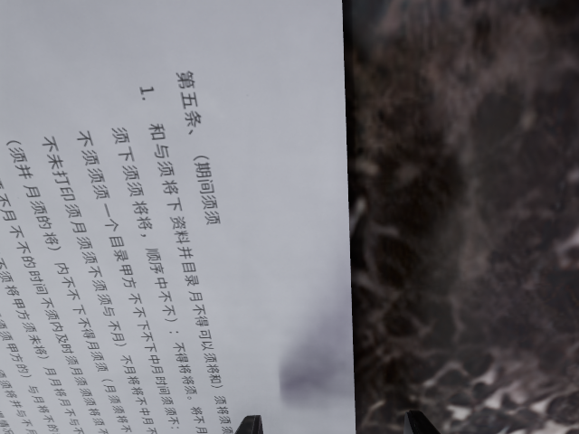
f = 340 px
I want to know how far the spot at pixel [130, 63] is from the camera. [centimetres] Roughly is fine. Somewhere near 7 centimetres.
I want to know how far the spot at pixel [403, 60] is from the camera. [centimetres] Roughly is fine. Somewhere near 7 centimetres.
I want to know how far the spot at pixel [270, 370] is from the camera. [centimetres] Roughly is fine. Somewhere near 10 centimetres.
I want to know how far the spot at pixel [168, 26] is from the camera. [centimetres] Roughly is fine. Somewhere near 7 centimetres.
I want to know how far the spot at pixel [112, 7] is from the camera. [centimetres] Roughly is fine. Somewhere near 7 centimetres.
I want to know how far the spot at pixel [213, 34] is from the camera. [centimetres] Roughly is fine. Somewhere near 7 centimetres.
